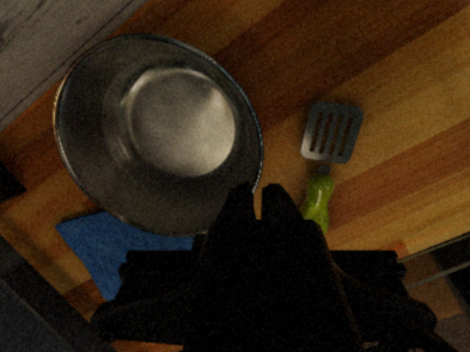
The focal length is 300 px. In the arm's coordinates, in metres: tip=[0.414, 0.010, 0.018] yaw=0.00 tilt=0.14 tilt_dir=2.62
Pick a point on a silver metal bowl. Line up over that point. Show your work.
Silver metal bowl: at (126, 135)
Going straight down, the gripper lands at: (266, 160)
Offset right in the picture: about -0.099 m
Offset up in the picture: about 0.016 m
Picture right, in the arm's axes = (cos(yaw), sin(yaw)) = (cos(0.00), sin(0.00)) = (1.000, 0.000)
Picture up, in the arm's axes = (-sin(yaw), cos(yaw)) = (0.000, 1.000)
Move = offset right * picture right + offset up * picture up = -0.099 * (1.000, 0.000) + 0.016 * (0.000, 1.000) = (-0.099, 0.016) m
Target = tip + move = (0.414, 0.010) + (-0.099, 0.016) = (0.315, 0.026) m
Distance to move = sqrt((-0.099)^2 + 0.016^2) = 0.100 m
Lined up before moving (within 0.02 m)? 0.100 >= 0.02, so no
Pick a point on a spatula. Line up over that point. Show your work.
Spatula: at (354, 112)
Going straight down, the gripper lands at: (266, 160)
Offset right in the picture: about 0.054 m
Offset up in the picture: about 0.037 m
Picture right, in the arm's axes = (cos(yaw), sin(yaw)) = (cos(0.00), sin(0.00)) = (1.000, 0.000)
Picture up, in the arm's axes = (-sin(yaw), cos(yaw)) = (0.000, 1.000)
Move = offset right * picture right + offset up * picture up = 0.054 * (1.000, 0.000) + 0.037 * (0.000, 1.000) = (0.054, 0.037) m
Target = tip + move = (0.414, 0.010) + (0.054, 0.037) = (0.468, 0.047) m
Distance to move = sqrt(0.054^2 + 0.037^2) = 0.065 m
Lined up before moving (within 0.02 m)? 0.065 >= 0.02, so no
